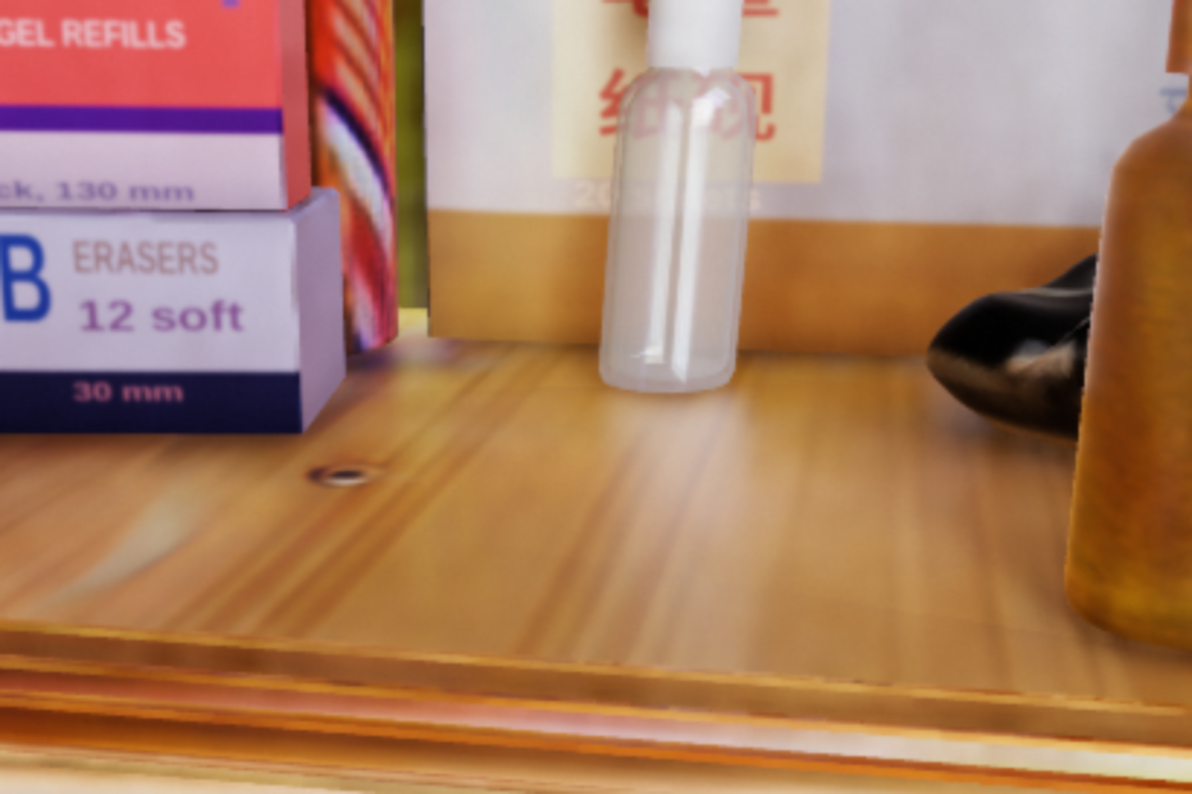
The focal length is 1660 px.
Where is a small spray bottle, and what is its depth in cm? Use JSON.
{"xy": [678, 143], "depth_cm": 33.2}
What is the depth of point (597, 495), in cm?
28.1
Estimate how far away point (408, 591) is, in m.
0.24
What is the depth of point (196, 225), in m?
0.30
